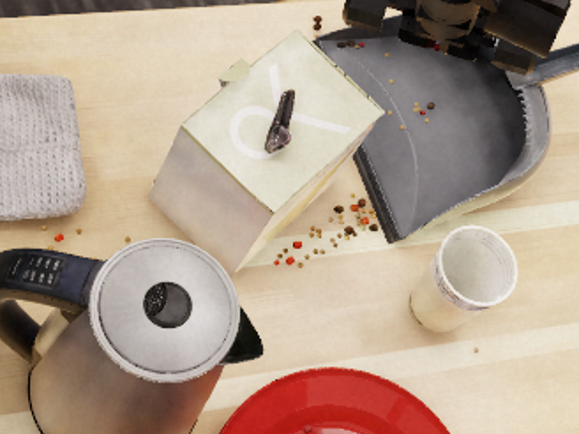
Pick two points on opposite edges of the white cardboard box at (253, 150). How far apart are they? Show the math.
True span ≈ 21.5 cm
Opposite edges: (178, 226), (337, 67)
Apparent span = √((337 − 178)² + (226 − 67)²) = 225 px
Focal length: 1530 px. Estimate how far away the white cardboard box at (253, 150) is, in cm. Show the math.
Depth = focal length × true span ÷ apparent span = 1530 × 21.5 ÷ 225 = 146.2 cm
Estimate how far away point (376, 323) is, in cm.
148.2
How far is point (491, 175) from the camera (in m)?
1.599
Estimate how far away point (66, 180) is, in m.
1.402
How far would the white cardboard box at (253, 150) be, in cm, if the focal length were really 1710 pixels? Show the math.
Depth = focal length × true span ÷ apparent span = 1710 × 21.5 ÷ 225 = 163.4 cm
